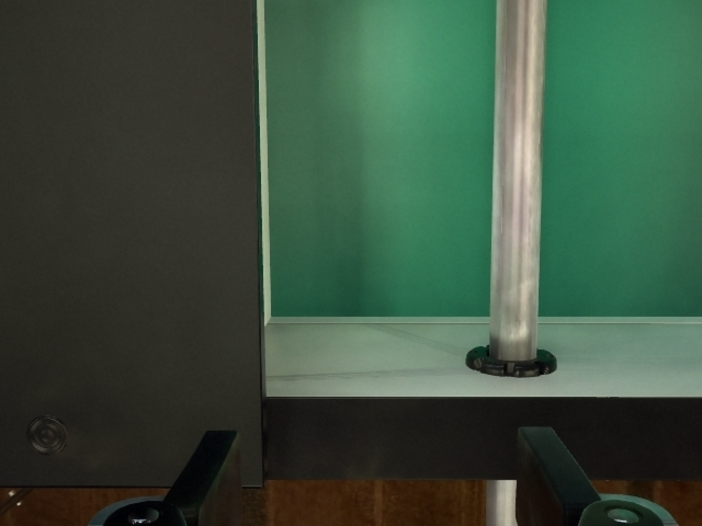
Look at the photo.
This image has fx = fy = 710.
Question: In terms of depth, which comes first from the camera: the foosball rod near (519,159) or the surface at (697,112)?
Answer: The foosball rod near (519,159)

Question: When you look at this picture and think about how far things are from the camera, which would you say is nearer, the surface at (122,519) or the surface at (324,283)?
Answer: The surface at (122,519)

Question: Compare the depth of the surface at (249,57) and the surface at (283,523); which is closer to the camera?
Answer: The surface at (249,57)

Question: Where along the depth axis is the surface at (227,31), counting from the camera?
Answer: 188 mm

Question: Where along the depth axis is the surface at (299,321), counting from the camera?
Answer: 305 mm

